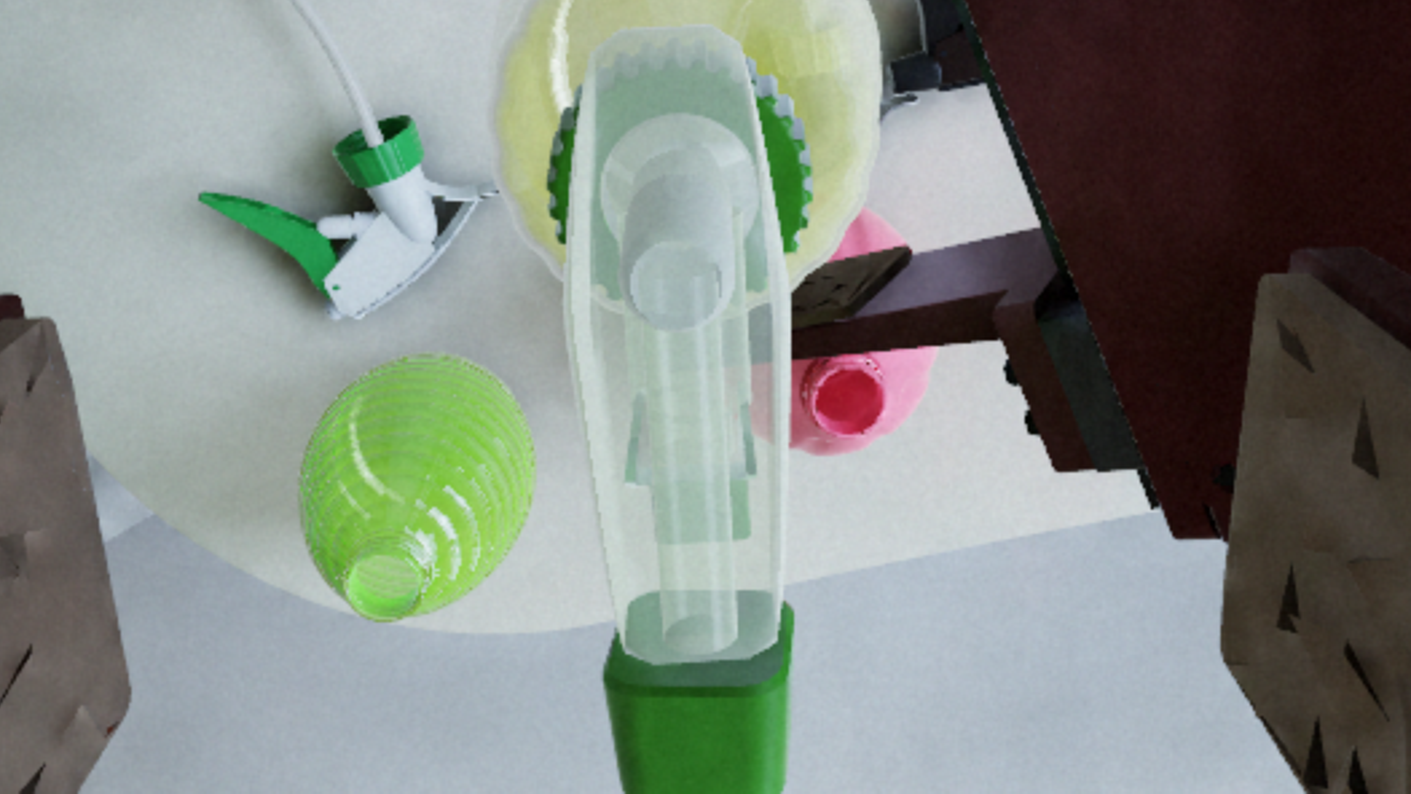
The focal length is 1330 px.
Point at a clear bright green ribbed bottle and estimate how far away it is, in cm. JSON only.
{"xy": [417, 516], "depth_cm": 42.8}
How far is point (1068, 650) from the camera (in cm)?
104.4
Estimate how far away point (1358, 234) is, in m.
0.144
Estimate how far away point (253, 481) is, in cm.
54.0
